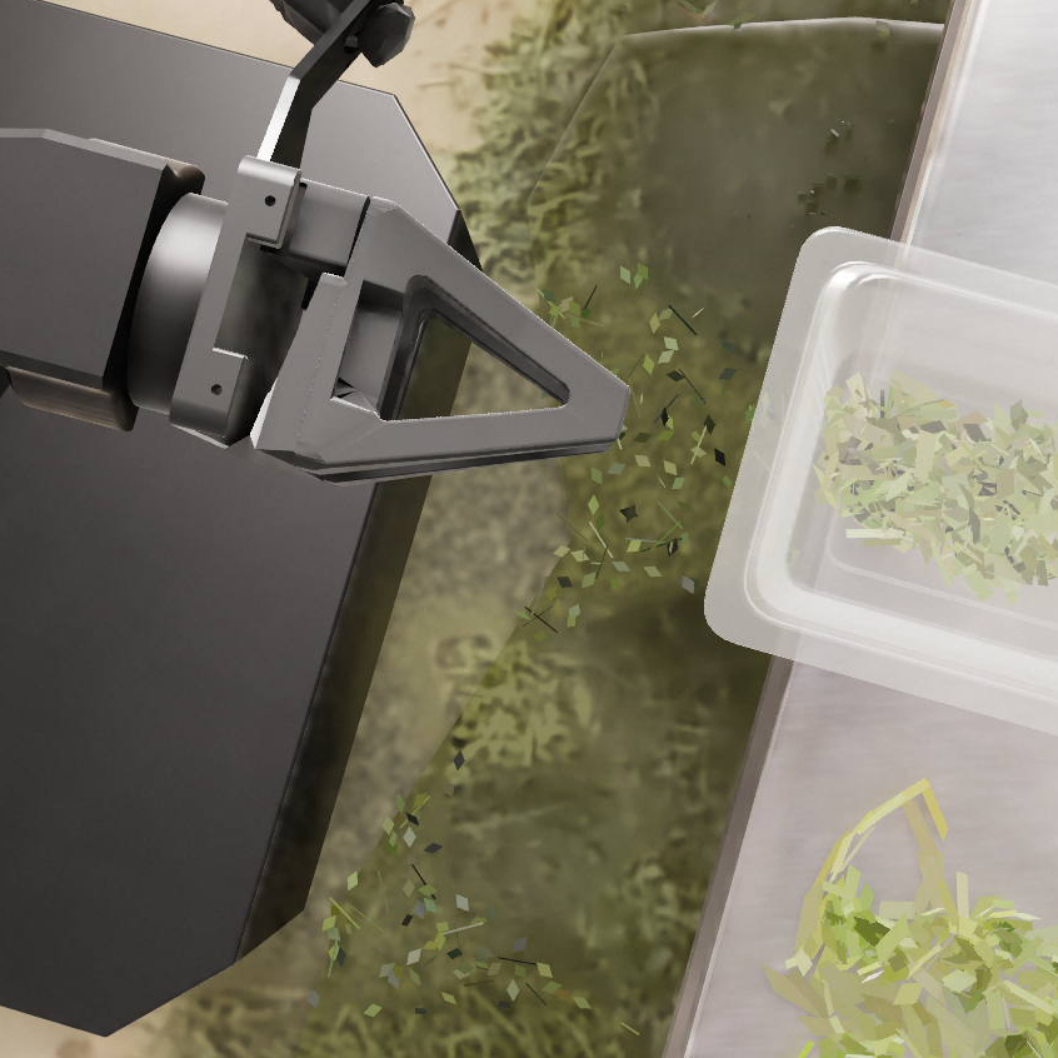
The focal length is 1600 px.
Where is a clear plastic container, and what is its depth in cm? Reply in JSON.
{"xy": [1029, 583], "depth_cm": 39.5}
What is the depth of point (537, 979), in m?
1.171
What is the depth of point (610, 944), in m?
1.159
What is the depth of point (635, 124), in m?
1.219
